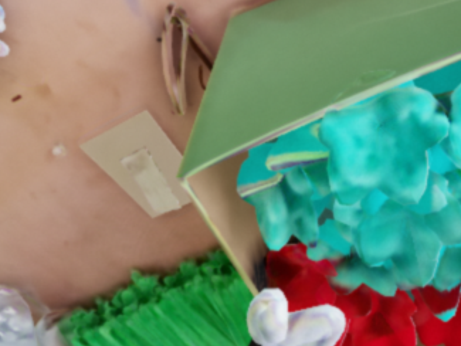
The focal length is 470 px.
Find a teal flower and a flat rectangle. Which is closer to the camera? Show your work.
Teal flower: pixel (378, 135), depth ≈ 13.4 cm
Flat rectangle: pixel (121, 139), depth ≈ 30.0 cm
Comparison: 13.4 < 30.0
Closer: teal flower
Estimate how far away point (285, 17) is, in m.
0.21
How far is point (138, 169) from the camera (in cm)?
31.1
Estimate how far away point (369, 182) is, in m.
0.13
